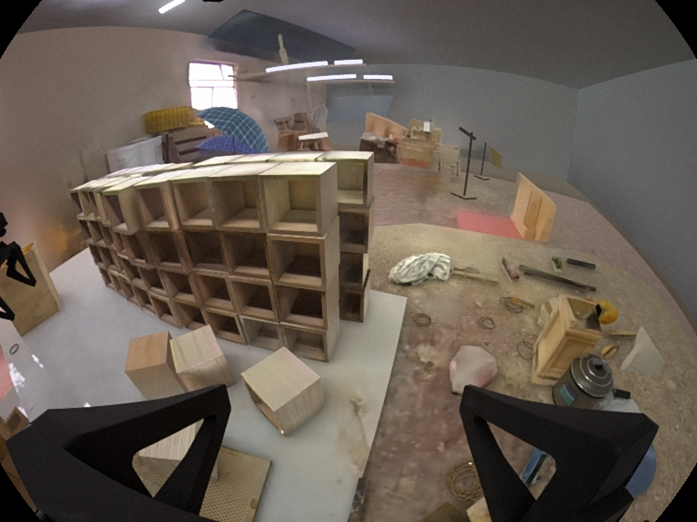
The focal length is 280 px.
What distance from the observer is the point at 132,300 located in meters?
0.625

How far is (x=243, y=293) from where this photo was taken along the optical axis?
1.614ft

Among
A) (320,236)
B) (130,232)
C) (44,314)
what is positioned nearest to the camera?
(320,236)

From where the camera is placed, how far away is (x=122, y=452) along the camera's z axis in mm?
39

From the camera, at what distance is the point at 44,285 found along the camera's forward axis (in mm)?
494

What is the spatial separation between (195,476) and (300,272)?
1.255ft

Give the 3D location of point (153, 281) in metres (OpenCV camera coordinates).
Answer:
(-0.461, 0.048, 0.545)

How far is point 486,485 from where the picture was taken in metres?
0.067

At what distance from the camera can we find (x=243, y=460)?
1.024ft

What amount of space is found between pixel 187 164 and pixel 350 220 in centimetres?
37.5

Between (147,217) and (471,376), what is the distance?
673mm

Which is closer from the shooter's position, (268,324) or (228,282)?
(228,282)

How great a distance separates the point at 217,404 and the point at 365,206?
0.418 meters

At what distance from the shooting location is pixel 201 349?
407mm

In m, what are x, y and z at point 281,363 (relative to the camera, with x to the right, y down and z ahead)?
(-0.101, 0.156, 0.394)

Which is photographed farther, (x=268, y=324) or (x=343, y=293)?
(x=343, y=293)

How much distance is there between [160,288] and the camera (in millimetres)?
537
